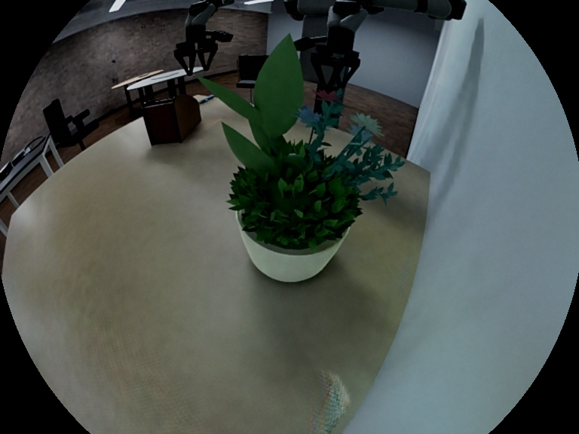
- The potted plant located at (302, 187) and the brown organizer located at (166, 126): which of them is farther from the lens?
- the brown organizer
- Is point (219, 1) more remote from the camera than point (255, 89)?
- yes
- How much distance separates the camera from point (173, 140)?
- about 448 millimetres
